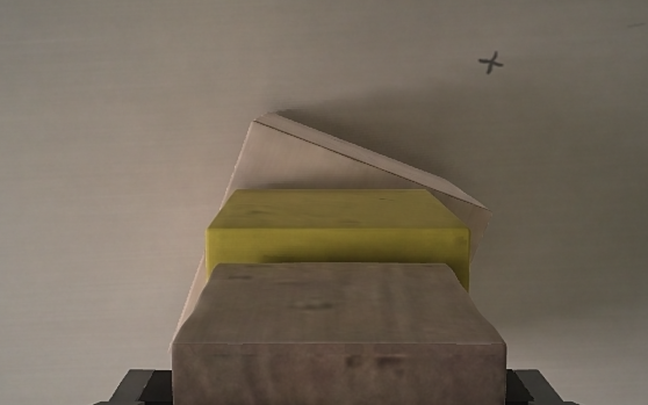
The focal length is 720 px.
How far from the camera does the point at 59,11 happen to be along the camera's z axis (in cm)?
29.0

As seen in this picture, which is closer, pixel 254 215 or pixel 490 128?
pixel 254 215

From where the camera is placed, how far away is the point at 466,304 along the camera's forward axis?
0.125m

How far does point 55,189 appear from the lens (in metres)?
0.302

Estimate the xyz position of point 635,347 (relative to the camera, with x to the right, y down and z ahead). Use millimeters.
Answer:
(137, 64, 317)

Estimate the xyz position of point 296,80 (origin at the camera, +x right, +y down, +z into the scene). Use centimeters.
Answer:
(-1.1, -5.0, 29.6)

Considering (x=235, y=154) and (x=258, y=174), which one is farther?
(x=235, y=154)

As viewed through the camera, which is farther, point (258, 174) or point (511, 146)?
point (511, 146)

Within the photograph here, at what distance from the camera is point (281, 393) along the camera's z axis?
107mm

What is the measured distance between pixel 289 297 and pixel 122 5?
203 mm

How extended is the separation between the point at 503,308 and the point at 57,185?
0.198 metres

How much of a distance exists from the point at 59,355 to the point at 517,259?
8.00 inches

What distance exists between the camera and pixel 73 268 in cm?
30.7

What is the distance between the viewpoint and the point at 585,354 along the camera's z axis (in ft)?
1.042

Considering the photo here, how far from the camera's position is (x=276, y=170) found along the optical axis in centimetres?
22.1

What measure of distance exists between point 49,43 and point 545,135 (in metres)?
0.207

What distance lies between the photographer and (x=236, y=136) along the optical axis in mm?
300
